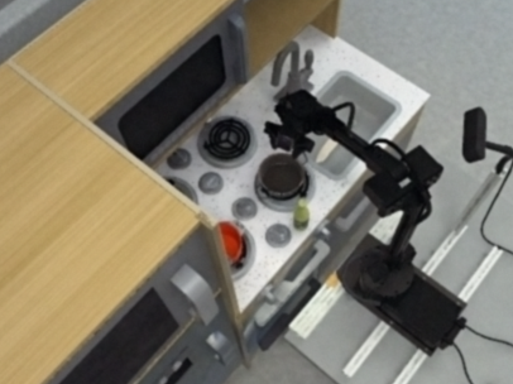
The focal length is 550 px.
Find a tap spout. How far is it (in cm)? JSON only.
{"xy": [295, 46], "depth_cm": 112.8}
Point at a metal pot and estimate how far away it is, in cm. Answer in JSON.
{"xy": [278, 167], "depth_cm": 119.8}
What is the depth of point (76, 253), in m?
0.653
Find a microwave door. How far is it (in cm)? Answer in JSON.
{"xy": [157, 105], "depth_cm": 85.6}
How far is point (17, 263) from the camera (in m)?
0.647
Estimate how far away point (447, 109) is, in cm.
202.7
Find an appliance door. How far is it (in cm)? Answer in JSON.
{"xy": [90, 368], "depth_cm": 67.6}
